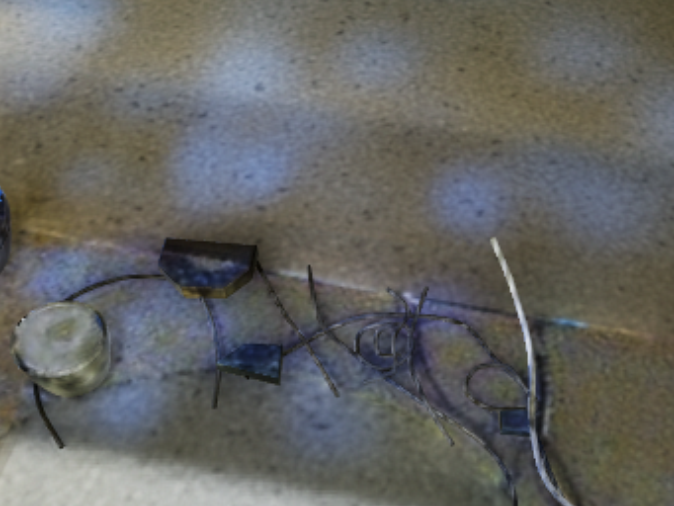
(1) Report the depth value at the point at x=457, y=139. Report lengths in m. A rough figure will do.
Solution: Around 1.5 m.
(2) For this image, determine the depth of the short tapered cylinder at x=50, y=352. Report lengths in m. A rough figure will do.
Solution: 1.2 m, roughly.
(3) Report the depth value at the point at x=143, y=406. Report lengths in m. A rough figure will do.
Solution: Its depth is about 1.2 m.
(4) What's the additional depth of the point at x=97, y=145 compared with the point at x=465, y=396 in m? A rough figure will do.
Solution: 0.3 m.
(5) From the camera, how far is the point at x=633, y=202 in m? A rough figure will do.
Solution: I'd say 1.4 m.
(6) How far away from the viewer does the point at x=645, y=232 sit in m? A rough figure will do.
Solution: Maybe 1.4 m.
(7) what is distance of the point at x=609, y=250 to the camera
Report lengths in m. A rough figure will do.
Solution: The point at x=609, y=250 sits about 1.3 m away.
